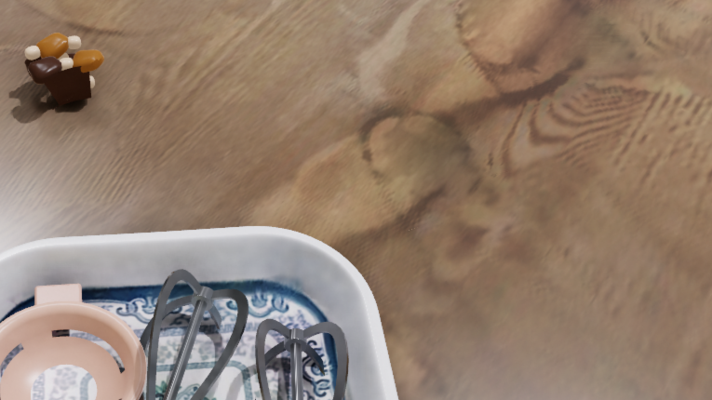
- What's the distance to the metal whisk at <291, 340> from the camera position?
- Maybe 42.7 centimeters.
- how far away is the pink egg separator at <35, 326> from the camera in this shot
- Estimated at 42.2 centimeters.
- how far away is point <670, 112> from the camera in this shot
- Depth: 55.8 centimeters.
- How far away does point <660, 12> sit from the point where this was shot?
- Roughly 60.5 centimeters from the viewpoint.
